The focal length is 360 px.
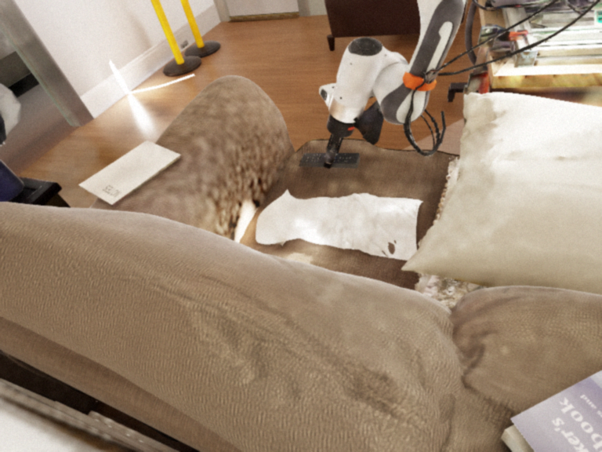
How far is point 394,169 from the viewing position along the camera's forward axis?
40.27 inches

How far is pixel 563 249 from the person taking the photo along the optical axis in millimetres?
508

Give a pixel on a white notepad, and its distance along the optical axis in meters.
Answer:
[119, 177], 0.790 meters

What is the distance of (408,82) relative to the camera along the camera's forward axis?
2.381 ft

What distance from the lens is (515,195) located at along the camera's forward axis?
0.547 m

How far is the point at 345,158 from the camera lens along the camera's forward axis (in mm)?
1024

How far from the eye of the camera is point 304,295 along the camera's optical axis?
386 millimetres

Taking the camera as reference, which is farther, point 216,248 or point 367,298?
point 216,248

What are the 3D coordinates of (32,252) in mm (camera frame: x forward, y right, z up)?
(431, -323, -32)

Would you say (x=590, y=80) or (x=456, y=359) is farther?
(x=590, y=80)

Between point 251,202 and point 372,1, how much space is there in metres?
2.118

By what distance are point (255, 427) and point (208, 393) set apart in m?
0.051

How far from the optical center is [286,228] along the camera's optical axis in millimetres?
947

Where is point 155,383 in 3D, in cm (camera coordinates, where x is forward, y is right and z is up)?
(33.4, -13.6, -14.6)

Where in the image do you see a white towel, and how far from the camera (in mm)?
(320, 217), 952 mm

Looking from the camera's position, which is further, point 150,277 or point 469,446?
point 150,277

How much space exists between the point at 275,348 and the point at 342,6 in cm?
275.4

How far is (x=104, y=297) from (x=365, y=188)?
75.3 centimetres

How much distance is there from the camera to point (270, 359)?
1.049 ft
